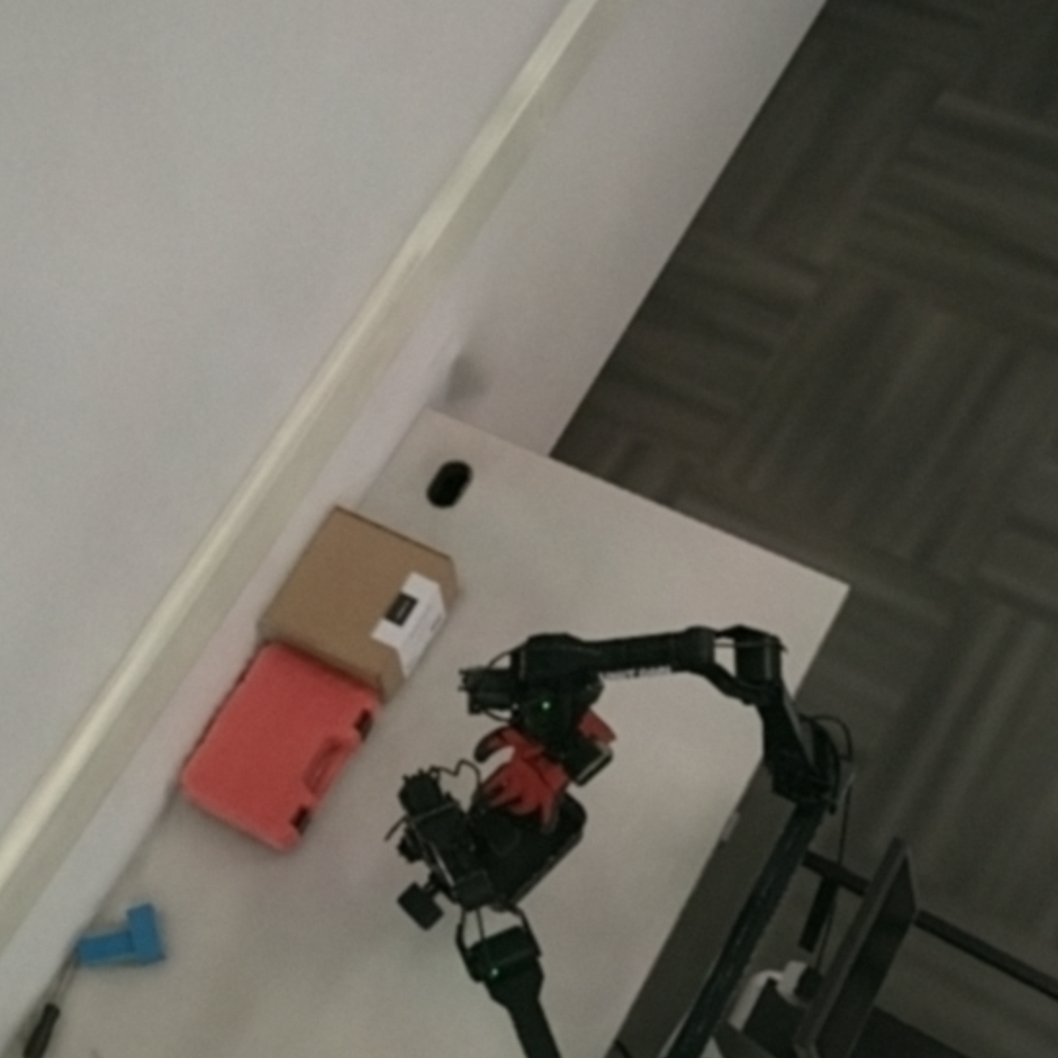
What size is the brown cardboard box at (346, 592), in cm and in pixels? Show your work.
Physical span ~ 24.8 cm
Opposite edges: (295, 563), (430, 639)
Span in the image = sqrt((430 - 295)**2 + (639 - 563)**2) = 155 px
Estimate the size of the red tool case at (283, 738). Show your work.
Physical span ~ 29.3 cm
Opposite edges: (229, 822), (330, 667)
Span in the image = sqrt((330 - 229)**2 + (822 - 667)**2) = 185 px
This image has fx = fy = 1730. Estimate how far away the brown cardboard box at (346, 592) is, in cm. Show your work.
Depth = focal length * physical span / span in the image = 1730 * 24.8 / 155 = 276.8 cm
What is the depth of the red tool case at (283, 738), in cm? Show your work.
Depth = focal length * physical span / span in the image = 1730 * 29.3 / 185 = 274.0 cm
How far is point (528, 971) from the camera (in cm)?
201.8
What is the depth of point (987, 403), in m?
3.719
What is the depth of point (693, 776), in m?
2.646
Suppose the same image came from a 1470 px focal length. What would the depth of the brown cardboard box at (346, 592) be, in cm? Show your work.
Depth = focal length * physical span / span in the image = 1470 * 24.8 / 155 = 235.2 cm
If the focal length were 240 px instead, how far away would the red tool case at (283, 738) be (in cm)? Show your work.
Depth = focal length * physical span / span in the image = 240 * 29.3 / 185 = 38.0 cm
